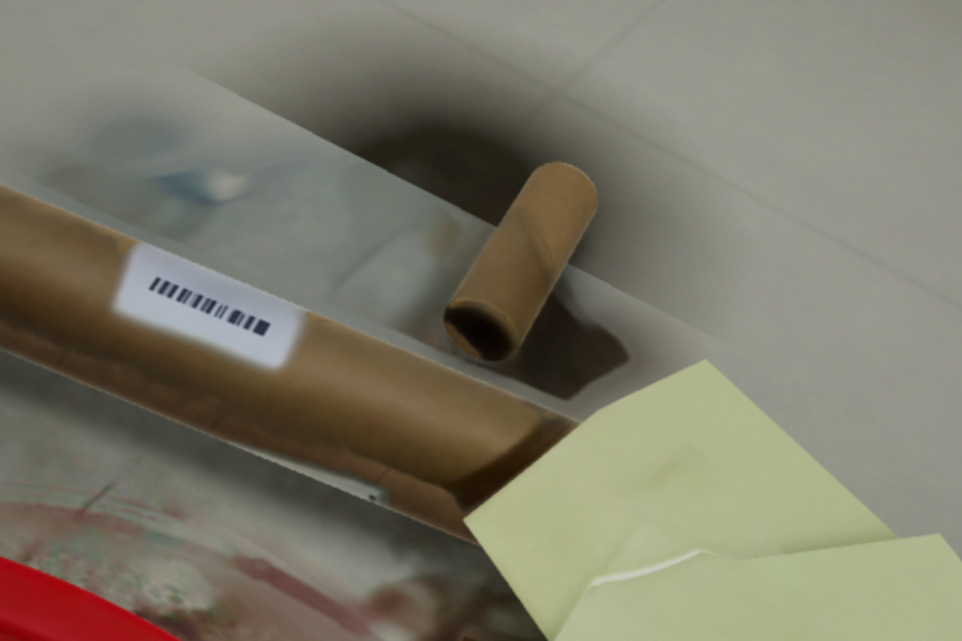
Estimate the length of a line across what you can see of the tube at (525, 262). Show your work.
Real size ~ 4.8 cm
Opposite edges: (489, 242), (556, 280)
Size in the image = sqrt((556 - 489)**2 + (280 - 242)**2) = 77 px
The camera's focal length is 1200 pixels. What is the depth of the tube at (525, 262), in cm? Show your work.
Distance from the camera = focal length * real size / size in the image = 1200 * 4.8 / 77 = 74.8 cm
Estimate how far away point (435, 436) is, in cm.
56.0
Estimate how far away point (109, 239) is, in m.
0.578
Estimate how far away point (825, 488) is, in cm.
58.1
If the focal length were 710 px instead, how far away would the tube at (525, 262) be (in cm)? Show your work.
Distance from the camera = focal length * real size / size in the image = 710 * 4.8 / 77 = 44.3 cm
